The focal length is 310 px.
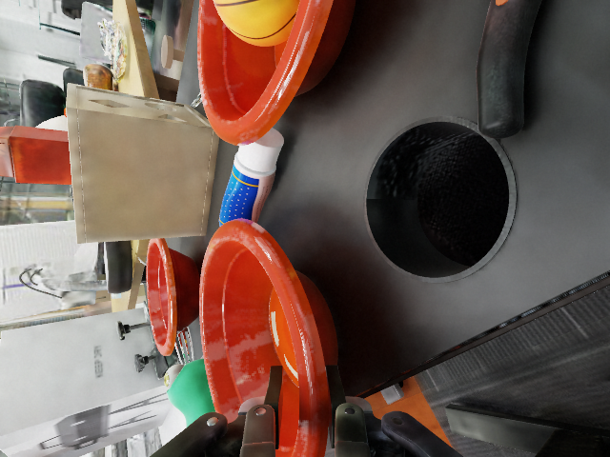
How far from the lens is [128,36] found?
2.408ft

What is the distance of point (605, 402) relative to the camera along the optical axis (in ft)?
2.106

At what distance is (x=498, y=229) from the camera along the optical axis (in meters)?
0.166

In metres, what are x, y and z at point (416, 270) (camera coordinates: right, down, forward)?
(0.059, 0.022, 0.162)

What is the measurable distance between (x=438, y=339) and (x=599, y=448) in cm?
74.9

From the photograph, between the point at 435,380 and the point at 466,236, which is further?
the point at 435,380

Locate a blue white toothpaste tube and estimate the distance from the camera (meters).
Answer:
[254, 191], 0.246 meters

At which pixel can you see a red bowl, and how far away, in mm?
(178, 284), 401 mm

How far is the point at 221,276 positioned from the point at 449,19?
0.745ft

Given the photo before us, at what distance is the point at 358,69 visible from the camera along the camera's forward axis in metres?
0.176

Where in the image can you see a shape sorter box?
(144,149)

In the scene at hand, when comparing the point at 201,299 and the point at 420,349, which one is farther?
the point at 201,299

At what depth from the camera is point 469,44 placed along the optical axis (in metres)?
0.126

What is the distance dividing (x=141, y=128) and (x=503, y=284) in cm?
32.9

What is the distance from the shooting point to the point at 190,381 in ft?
1.085

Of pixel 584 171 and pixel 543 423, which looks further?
pixel 543 423

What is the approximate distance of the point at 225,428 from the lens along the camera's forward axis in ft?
0.402

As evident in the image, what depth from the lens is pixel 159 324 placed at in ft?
1.582

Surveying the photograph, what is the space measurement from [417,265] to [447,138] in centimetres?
7.4

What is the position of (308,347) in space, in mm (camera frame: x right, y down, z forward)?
(2, 56, 143)
